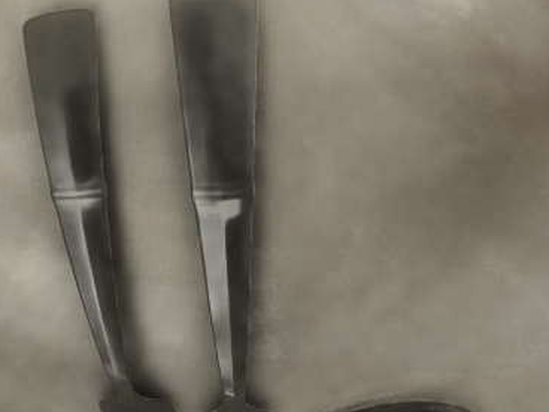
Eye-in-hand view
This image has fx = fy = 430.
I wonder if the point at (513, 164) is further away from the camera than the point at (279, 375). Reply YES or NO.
NO
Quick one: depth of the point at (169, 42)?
9.7 cm
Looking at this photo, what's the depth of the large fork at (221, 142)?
10.2 cm
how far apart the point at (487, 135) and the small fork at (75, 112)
11.2 cm
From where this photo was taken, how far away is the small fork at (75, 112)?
9.6 cm
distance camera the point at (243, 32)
9.4 cm
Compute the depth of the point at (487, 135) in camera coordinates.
11.2 cm
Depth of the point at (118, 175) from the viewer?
10.8 cm
